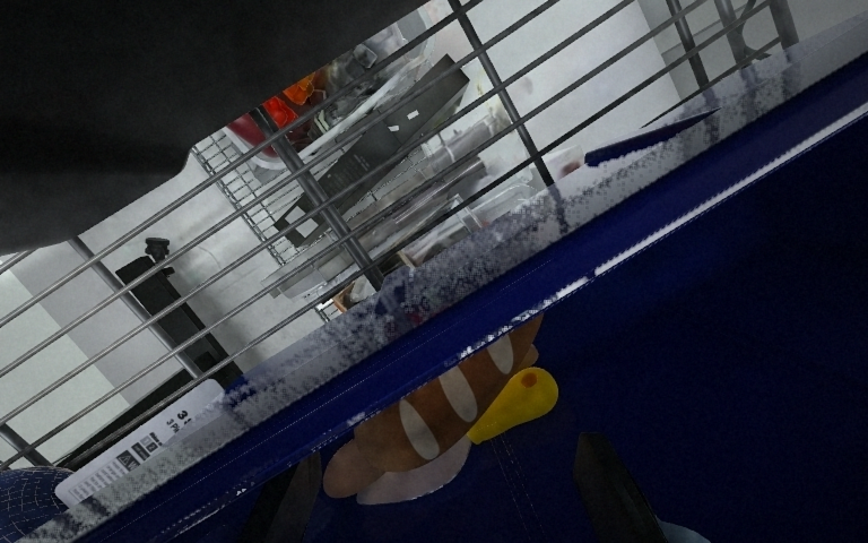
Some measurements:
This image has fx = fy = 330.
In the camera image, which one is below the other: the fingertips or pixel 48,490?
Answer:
pixel 48,490
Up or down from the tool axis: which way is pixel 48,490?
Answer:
down
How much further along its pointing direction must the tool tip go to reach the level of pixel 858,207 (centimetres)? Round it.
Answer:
6 centimetres
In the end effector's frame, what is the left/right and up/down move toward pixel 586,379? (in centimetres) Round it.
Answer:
right by 8 centimetres; down by 2 centimetres
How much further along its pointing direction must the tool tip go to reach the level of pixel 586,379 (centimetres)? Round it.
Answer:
5 centimetres
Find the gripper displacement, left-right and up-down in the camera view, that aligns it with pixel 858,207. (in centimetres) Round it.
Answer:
right by 19 centimetres; up by 7 centimetres
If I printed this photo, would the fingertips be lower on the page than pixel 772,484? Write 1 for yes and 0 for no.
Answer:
0
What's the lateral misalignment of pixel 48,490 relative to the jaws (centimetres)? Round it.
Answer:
left by 19 centimetres
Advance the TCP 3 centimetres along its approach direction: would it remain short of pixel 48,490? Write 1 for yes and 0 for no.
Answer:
0
